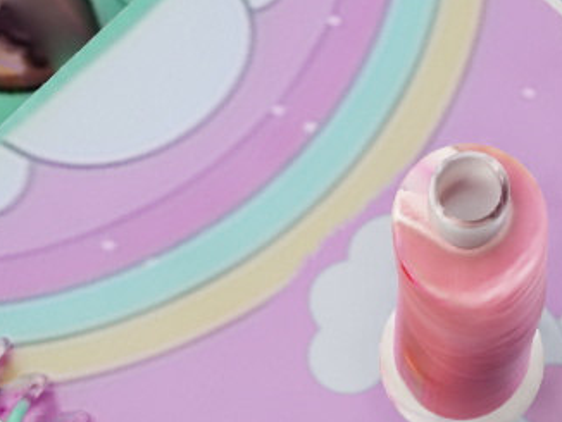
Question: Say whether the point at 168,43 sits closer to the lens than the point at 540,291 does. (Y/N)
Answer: N

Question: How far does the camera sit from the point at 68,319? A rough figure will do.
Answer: Approx. 17 inches

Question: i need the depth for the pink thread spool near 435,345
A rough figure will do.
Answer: Approx. 15 inches

